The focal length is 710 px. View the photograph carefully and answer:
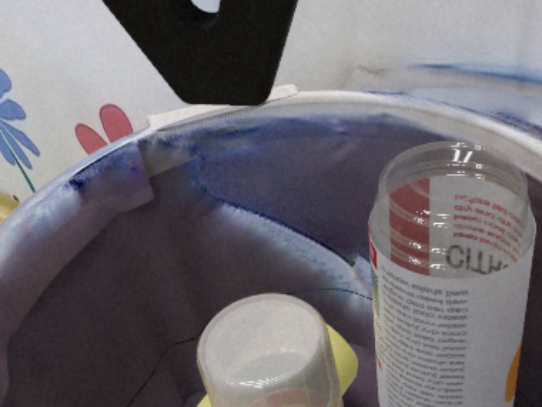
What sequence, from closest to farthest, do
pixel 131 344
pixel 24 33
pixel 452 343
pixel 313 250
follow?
pixel 452 343 → pixel 131 344 → pixel 313 250 → pixel 24 33

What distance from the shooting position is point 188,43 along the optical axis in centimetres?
10.6

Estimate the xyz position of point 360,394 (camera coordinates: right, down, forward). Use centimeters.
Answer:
(5.3, 11.3, 41.6)

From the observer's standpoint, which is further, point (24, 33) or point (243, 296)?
point (24, 33)

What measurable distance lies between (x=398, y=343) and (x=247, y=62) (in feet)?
0.656

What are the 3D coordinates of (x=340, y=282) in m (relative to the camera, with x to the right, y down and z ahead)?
(0.041, 0.046, 0.415)

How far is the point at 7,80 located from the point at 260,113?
362 millimetres

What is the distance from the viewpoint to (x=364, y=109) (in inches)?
13.73

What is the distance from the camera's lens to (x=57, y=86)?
58.9 centimetres

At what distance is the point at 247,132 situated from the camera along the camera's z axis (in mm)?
362

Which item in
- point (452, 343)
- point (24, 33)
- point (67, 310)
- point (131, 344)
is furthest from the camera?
point (24, 33)

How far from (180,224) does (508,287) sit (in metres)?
0.179

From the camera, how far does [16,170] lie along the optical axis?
0.752 m

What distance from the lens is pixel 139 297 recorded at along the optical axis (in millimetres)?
369

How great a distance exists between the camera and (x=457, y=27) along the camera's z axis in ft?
1.152

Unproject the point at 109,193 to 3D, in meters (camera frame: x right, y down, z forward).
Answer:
(-0.076, -0.005, 0.338)

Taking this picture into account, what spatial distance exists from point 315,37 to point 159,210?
0.436 ft

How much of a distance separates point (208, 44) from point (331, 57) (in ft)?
1.010

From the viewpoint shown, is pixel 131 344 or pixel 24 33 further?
pixel 24 33

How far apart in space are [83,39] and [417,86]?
0.880 feet

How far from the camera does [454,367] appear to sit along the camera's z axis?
0.902 feet

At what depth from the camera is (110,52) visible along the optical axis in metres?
0.521
